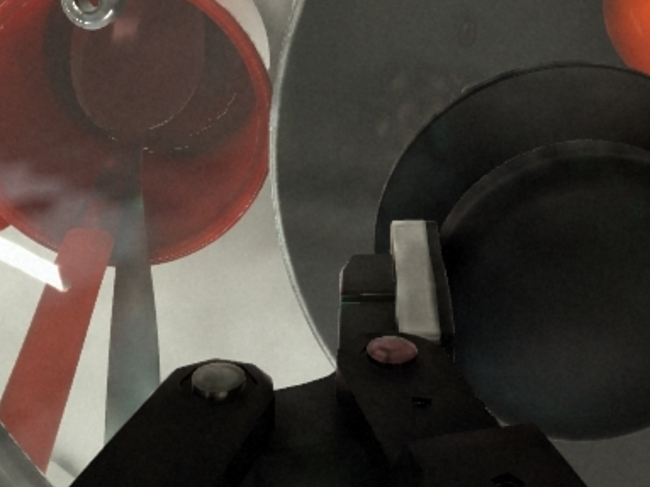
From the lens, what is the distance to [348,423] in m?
0.119

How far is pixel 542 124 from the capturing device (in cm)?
16.8

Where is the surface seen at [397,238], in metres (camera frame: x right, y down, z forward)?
(0.010, -0.001, 0.154)

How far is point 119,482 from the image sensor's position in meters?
0.103

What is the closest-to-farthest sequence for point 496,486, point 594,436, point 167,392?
point 496,486, point 167,392, point 594,436

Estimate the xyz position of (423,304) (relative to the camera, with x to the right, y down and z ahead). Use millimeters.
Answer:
(12, 7, 136)

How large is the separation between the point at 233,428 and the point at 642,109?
0.088 m

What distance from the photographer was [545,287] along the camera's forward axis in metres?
0.153

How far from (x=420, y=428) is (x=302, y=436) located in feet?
0.044

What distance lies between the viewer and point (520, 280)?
153mm

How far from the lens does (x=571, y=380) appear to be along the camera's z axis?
0.519ft

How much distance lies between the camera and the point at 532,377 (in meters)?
0.159

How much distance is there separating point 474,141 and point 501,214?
0.021 m

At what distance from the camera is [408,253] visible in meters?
0.150

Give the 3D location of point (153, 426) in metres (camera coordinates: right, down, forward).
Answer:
(-0.016, 0.018, 0.111)

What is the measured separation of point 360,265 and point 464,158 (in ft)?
0.090

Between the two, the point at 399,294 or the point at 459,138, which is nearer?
the point at 399,294

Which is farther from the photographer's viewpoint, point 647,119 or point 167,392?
point 647,119

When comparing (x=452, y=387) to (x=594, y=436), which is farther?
(x=594, y=436)

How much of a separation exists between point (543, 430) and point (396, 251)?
0.122ft

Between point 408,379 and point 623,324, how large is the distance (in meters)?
0.047

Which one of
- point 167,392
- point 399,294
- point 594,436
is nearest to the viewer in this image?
point 167,392

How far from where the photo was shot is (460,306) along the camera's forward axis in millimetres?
157
